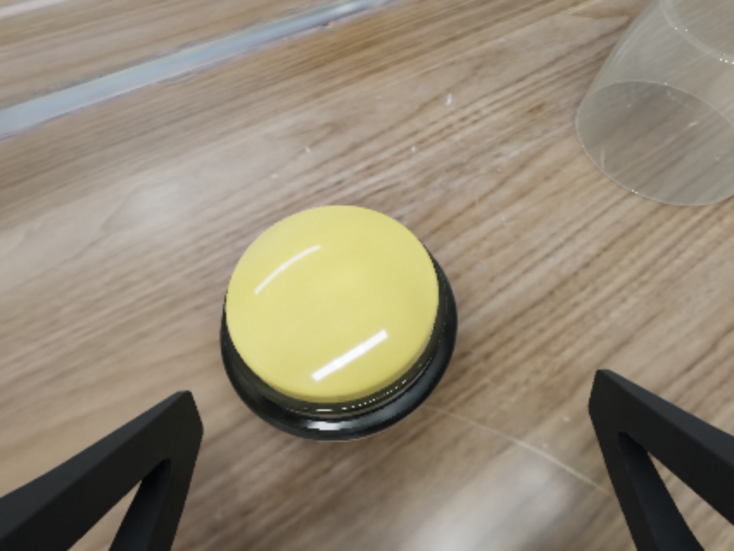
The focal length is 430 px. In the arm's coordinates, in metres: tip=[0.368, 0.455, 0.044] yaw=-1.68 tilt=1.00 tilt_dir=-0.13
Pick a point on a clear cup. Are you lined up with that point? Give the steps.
Clear cup: pixel (665, 106)
Spot straight below the gripper: (398, 429)
Offset right in the picture ~ 0.115 m
Offset up in the picture ~ 0.114 m
Picture right, in the arm's axes = (cos(yaw), sin(yaw)) = (cos(-1.68), sin(-1.68)) = (-0.109, -0.994)
Picture up, in the arm's axes = (-sin(yaw), cos(yaw)) = (0.994, -0.109)
Move = offset right * picture right + offset up * picture up = 0.115 * (-0.109, -0.994) + 0.114 * (0.994, -0.109) = (0.101, -0.127) m
New position = tip + move = (0.368, 0.455) + (0.101, -0.127) = (0.469, 0.328) m
Distance to move = sqrt(0.101**2 + (-0.127)**2) = 0.162 m
Lined up (within 0.02 m)? 0.162 >= 0.02, so no
